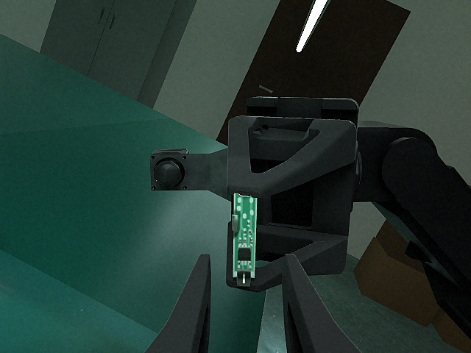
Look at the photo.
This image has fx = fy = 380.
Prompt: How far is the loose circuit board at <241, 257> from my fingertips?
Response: 0.015 m

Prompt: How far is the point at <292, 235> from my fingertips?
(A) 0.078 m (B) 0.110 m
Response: (A) 0.078 m

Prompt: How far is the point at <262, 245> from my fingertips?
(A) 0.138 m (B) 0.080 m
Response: (B) 0.080 m

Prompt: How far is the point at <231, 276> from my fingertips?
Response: 0.027 m

